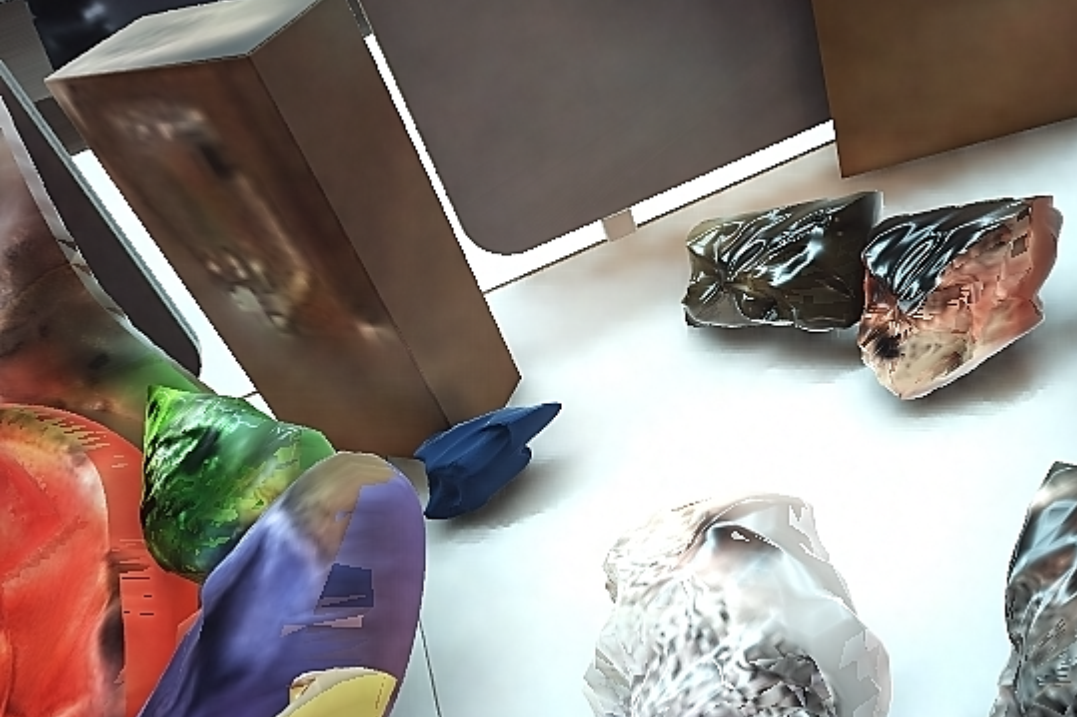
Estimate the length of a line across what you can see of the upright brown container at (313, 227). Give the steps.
True span ≈ 24.2 cm
Endpoints: (177, 9), (440, 431)
Span in the image = √((440 - 177)² + (431 - 9)²) = 497 px
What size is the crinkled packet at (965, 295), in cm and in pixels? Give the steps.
True span ≈ 8.5 cm
Endpoints: (863, 312), (1042, 284)
Span in the image = √((1042 - 863)² + (312 - 284)²) = 181 px
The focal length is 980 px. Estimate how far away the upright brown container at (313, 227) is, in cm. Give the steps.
Distance = focal length × true span / span in the image = 980 × 24.2 / 497 = 47.7 cm
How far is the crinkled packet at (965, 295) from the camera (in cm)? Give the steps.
Distance = focal length × true span / span in the image = 980 × 8.5 / 181 = 46.0 cm
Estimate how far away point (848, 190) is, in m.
0.662
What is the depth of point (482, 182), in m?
0.642
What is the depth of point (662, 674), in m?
0.320
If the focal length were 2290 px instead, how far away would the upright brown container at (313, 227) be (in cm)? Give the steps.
Distance = focal length × true span / span in the image = 2290 × 24.2 / 497 = 111.5 cm
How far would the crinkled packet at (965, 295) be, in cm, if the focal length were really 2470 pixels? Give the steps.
Distance = focal length × true span / span in the image = 2470 × 8.5 / 181 = 116.0 cm
